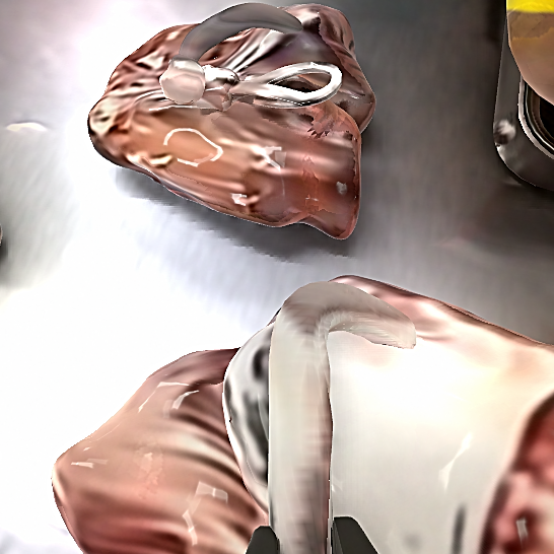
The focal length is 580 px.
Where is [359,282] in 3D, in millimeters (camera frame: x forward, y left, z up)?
(186, -26, -2)

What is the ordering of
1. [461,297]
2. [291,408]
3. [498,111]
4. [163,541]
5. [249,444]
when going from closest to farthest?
[291,408], [249,444], [163,541], [461,297], [498,111]

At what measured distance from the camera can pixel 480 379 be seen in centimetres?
13.5

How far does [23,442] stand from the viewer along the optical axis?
11.18 inches

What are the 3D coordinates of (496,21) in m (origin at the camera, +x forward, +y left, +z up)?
(0.397, -0.147, 0.171)

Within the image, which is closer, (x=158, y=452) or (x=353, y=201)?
(x=158, y=452)

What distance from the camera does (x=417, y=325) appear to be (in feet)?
0.532

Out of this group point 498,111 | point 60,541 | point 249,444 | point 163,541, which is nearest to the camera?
point 249,444

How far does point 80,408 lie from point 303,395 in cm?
22.8

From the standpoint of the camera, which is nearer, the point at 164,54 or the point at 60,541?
the point at 60,541

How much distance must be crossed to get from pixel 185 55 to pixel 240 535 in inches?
8.67

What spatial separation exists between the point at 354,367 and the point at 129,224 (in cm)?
23.6

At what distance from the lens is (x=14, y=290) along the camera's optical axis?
1.046 feet

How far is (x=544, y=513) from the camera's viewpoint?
0.101 metres

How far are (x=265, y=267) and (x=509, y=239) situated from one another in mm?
138

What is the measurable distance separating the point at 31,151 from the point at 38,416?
0.167m

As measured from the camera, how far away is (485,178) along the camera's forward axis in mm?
346

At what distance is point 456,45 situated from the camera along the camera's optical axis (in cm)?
38.9

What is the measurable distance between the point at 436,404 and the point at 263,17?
0.234m

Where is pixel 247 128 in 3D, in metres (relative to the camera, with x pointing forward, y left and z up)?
(0.288, 0.015, 0.073)

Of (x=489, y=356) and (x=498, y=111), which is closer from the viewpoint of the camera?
(x=489, y=356)

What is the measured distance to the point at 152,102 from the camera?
29.5cm

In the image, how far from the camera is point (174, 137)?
0.295 meters
